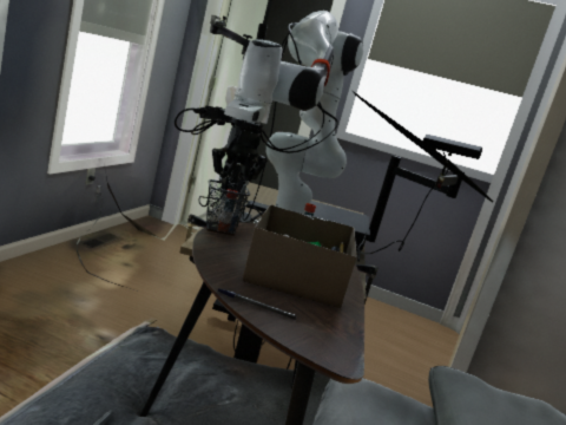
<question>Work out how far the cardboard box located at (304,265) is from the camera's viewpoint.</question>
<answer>1.05 m</answer>
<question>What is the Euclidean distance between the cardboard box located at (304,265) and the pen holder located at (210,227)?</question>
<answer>0.35 m</answer>
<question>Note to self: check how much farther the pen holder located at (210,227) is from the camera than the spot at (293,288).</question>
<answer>0.25 m</answer>
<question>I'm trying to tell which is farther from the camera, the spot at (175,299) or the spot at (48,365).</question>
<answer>the spot at (175,299)</answer>
